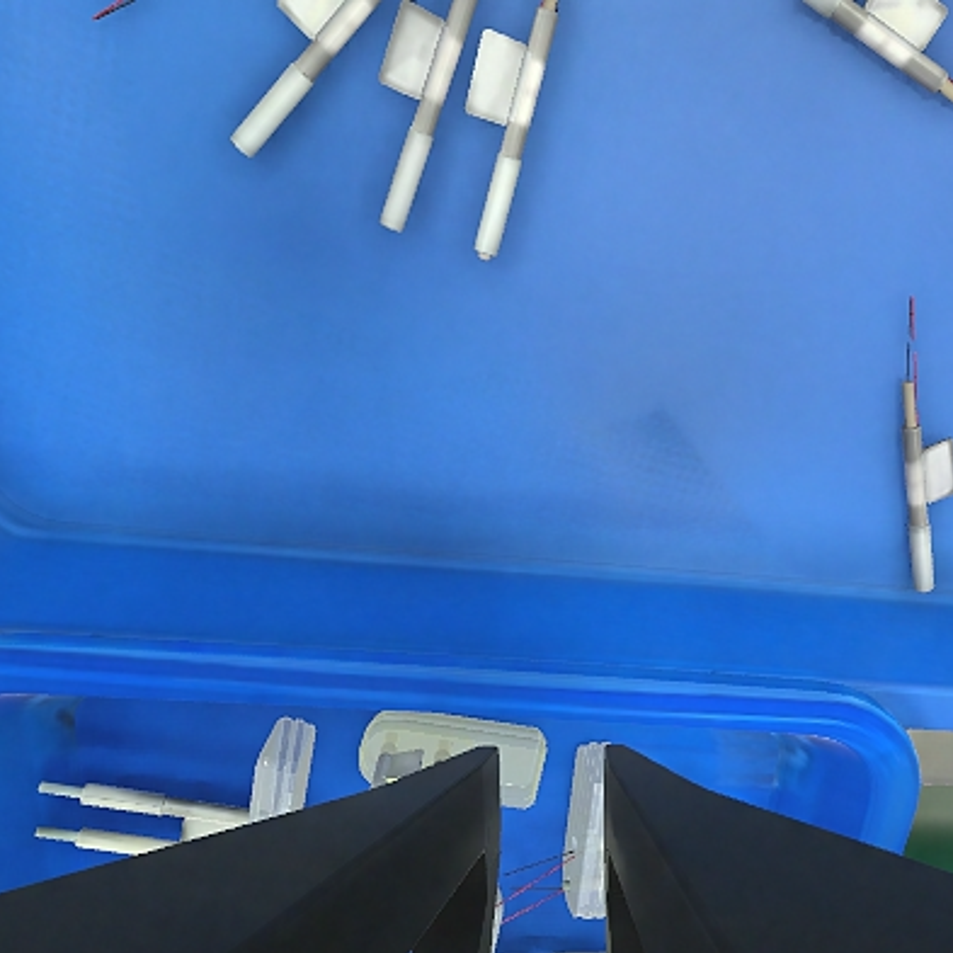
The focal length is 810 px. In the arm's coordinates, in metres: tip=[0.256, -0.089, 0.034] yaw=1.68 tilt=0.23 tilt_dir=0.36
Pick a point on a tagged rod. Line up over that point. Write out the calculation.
Tagged rod: pixel (927, 474)
Going straight down, the gripper lands at: (543, 475)
Error right in the picture ~ 0.099 m
Error up in the picture ~ -0.001 m
Picture right, in the arm's axes = (cos(yaw), sin(yaw)) = (cos(1.68), sin(1.68)) = (-0.109, 0.994)
Picture up, in the arm's axes = (-sin(yaw), cos(yaw)) = (-0.994, -0.109)
Move = error right * picture right + error up * picture up = 0.099 * (-0.109, 0.994) + (-0.001) * (-0.994, -0.109) = (-0.010, 0.099) m
New position = tip + move = (0.256, -0.089) + (-0.010, 0.099) = (0.246, 0.010) m
Distance to move = sqrt((-0.010)**2 + 0.099**2) = 0.100 m
Lined up to begin with (within 0.02 m)? 0.100 >= 0.02, so no
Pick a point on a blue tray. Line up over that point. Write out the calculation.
Blue tray: pixel (40, 384)
Going straight down, the gripper lands at: (543, 475)
Error right in the picture ~ -0.116 m
Error up in the picture ~ 0.026 m
Picture right, in the arm's axes = (cos(yaw), sin(yaw)) = (cos(1.68), sin(1.68)) = (-0.109, 0.994)
Picture up, in the arm's axes = (-sin(yaw), cos(yaw)) = (-0.994, -0.109)
Move = error right * picture right + error up * picture up = -0.116 * (-0.109, 0.994) + 0.026 * (-0.994, -0.109) = (-0.013, -0.118) m
New position = tip + move = (0.256, -0.089) + (-0.013, -0.118) = (0.243, -0.207) m
Distance to move = sqrt((-0.013)**2 + (-0.118)**2) = 0.119 m
Lined up to begin with (within 0.02 m)? 0.119 >= 0.02, so no
